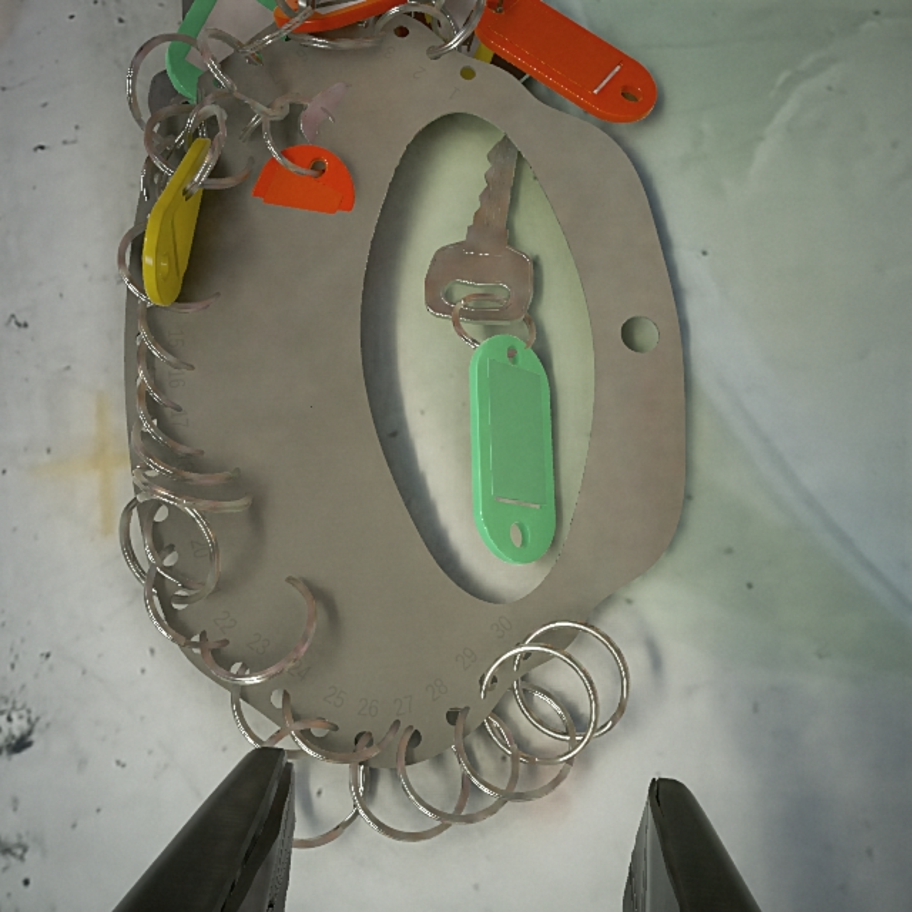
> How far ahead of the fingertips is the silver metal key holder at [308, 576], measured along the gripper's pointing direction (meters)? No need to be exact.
0.09m
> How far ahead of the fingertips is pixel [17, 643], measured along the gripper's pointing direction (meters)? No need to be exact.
0.08m
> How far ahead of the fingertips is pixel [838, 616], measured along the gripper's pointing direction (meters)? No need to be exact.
0.10m
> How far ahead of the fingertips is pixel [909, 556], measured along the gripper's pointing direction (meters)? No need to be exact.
0.11m
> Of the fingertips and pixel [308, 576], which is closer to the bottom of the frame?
The fingertips
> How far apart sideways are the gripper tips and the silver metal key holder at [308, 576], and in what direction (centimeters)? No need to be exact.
Left by 4cm
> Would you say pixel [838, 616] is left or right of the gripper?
Right
